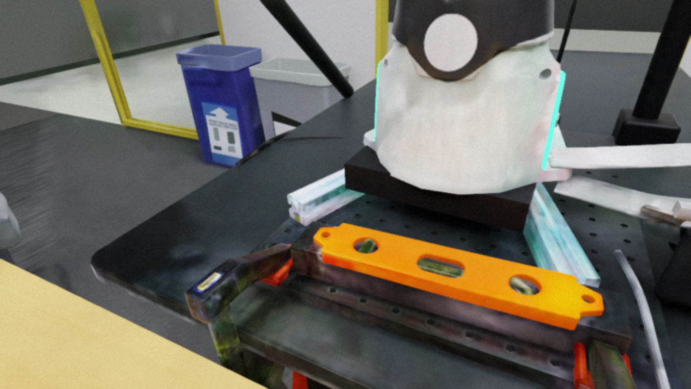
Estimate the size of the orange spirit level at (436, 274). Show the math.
Real size ~ 22.0 cm
Endpoints: (300, 234), (631, 332)
Apparent size = sqrt((631 - 300)**2 + (332 - 234)**2) = 345 px
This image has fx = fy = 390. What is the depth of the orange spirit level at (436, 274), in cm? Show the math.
Distance from the camera = focal length * real size / apparent size = 390 * 22.0 / 345 = 24.9 cm
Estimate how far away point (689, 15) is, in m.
0.426
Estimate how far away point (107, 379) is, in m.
0.233
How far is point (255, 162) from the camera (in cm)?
52.8
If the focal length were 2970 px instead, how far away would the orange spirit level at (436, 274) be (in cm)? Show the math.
Distance from the camera = focal length * real size / apparent size = 2970 * 22.0 / 345 = 189.4 cm
